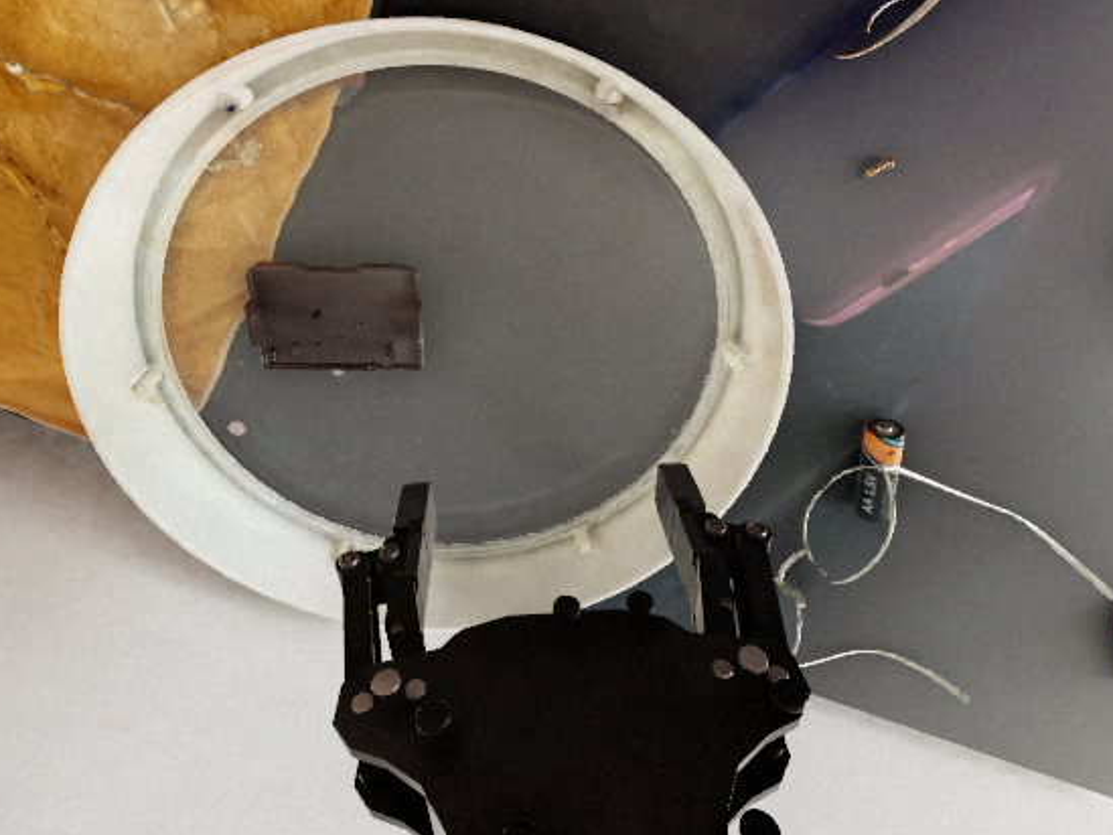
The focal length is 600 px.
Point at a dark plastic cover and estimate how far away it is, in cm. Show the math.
Location: (384, 309)
Opposite edges: (245, 316), (421, 316)
Size in the image = 421 - 245 = 176 px
Physical size ≈ 5.6 cm
Distance from the camera = focal length * physical size / size in the image = 600 * 5.6 / 176 = 19.1 cm
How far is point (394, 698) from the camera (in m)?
0.12
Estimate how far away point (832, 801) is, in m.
0.32
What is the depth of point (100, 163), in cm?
18.6
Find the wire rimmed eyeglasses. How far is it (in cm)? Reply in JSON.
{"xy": [844, 507], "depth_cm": 24.9}
